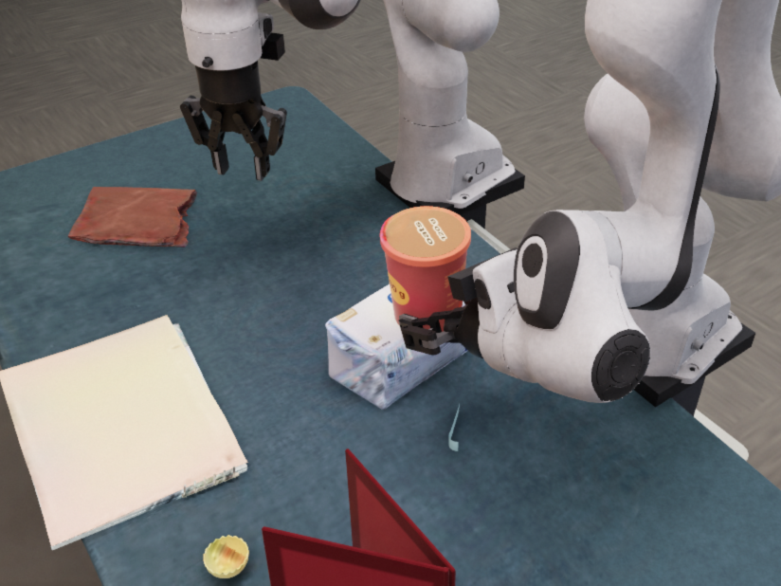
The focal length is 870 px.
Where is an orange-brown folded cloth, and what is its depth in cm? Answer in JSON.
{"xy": [107, 214], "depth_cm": 143.0}
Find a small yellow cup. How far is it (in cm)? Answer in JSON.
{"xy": [233, 551], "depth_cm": 95.6}
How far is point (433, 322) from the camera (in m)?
0.993
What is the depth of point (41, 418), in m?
1.084
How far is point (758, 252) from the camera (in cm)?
267.0
